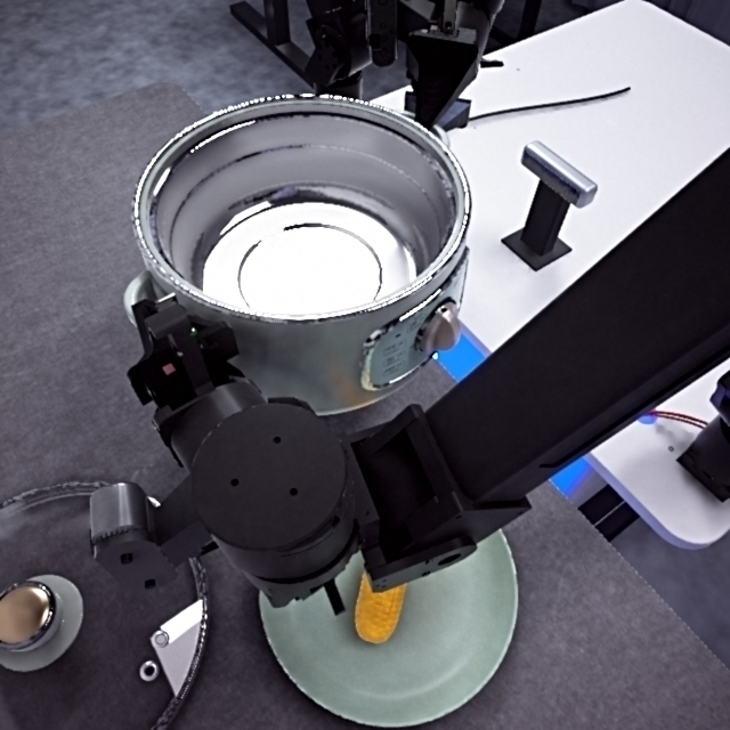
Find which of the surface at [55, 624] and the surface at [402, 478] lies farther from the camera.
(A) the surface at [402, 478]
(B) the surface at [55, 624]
(B) the surface at [55, 624]
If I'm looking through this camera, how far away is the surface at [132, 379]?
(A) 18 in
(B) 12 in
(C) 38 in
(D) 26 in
(B) 12 in
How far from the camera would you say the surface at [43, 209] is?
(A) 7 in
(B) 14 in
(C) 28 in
(C) 28 in
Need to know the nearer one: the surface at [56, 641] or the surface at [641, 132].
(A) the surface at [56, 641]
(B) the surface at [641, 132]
(A) the surface at [56, 641]
